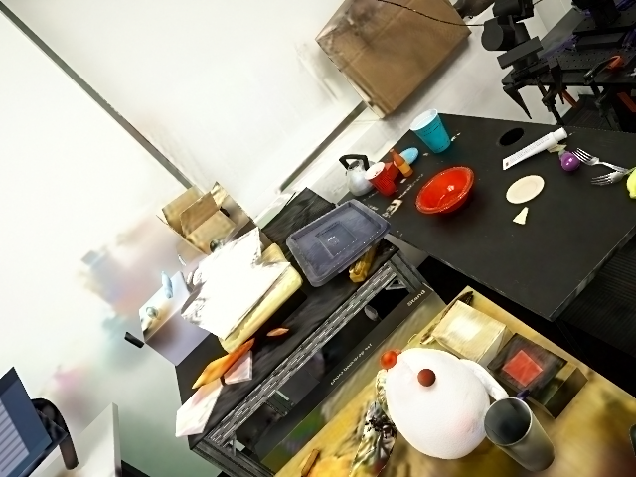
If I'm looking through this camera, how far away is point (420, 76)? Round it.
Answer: Point (420, 76) sits about 7 ft away.
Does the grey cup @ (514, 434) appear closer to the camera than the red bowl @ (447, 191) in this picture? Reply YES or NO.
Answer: YES.
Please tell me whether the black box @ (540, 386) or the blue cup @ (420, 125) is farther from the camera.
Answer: The blue cup is farther.
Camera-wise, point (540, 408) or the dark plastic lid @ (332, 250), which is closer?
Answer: It looks like point (540, 408) is nearer.
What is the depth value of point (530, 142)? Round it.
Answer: The camera is 5 ft from point (530, 142).
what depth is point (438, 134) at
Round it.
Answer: It's 6 ft away.
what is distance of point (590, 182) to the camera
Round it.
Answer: Around 4 ft.
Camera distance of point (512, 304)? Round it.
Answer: Looks like 7 ft.
